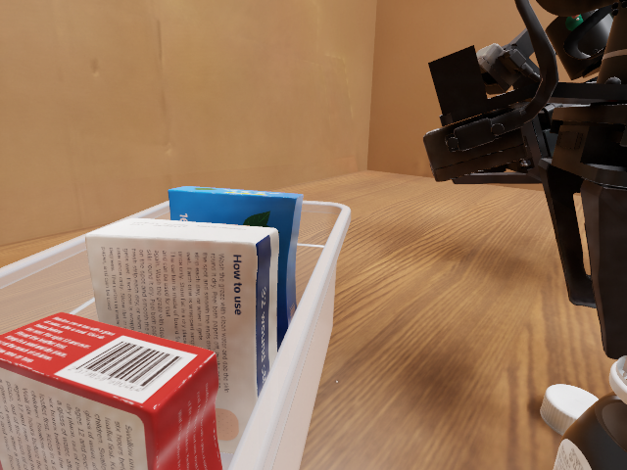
> Range to the point at (526, 419)?
22 cm.
> Find the distance between the point at (450, 84) and the camera.
17 cm.
> Does the point at (489, 42) or the point at (239, 191) sit farther from the camera?
The point at (489, 42).
